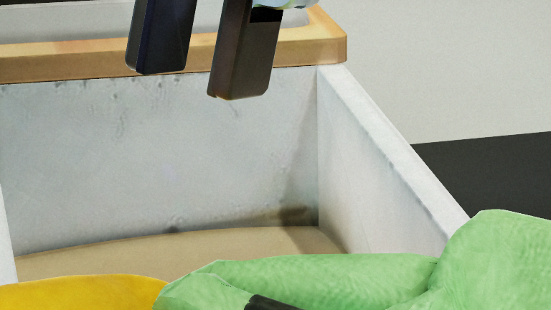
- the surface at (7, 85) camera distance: 35.6 in.
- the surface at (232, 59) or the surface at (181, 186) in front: The surface at (232, 59).
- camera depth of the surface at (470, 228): 21.2 in.
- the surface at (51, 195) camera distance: 36.3 in.
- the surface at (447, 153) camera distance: 79.0 in.
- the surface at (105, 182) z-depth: 36.4 in.
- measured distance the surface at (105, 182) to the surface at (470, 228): 16.0 in.
